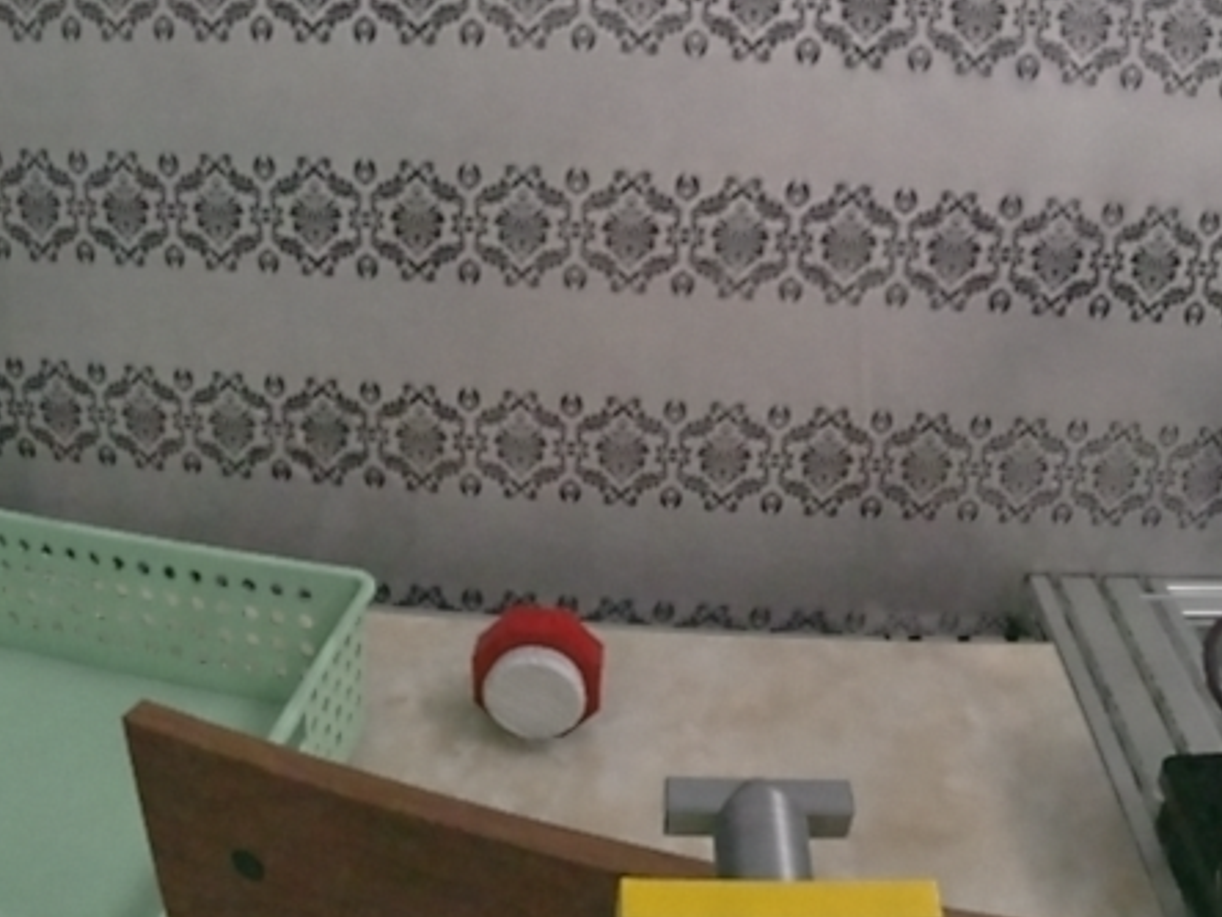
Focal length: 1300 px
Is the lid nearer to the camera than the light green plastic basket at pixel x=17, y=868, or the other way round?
The light green plastic basket.
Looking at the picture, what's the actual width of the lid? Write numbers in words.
Six centimetres.
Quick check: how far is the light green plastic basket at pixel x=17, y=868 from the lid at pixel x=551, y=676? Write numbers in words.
Twenty-six centimetres.
